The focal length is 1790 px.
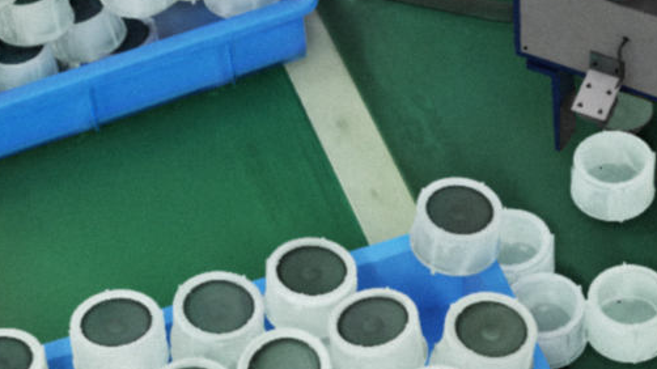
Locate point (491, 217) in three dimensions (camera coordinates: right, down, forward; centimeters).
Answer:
(11.7, 2.4, 128.1)

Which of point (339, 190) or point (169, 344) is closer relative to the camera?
point (169, 344)

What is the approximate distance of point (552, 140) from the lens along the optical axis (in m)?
1.482

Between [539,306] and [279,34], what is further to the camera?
[279,34]

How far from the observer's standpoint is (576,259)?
4.579ft

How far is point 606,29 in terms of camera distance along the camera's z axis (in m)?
1.274

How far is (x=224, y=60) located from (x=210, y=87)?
1.19 inches

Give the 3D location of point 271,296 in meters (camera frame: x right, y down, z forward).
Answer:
(-0.040, 0.078, 1.242)

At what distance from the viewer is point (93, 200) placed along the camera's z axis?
4.880 ft

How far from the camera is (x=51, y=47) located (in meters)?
1.489

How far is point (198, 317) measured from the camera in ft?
4.026

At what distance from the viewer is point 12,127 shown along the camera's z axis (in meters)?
1.500

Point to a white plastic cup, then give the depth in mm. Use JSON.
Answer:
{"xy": [623, 169], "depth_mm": 1441}

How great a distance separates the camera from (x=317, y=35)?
1588 mm

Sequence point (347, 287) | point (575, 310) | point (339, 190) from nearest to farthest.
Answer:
point (347, 287), point (575, 310), point (339, 190)

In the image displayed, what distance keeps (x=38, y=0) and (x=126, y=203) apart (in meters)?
0.180

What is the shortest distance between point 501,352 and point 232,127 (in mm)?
428

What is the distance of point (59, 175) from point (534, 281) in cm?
42.4
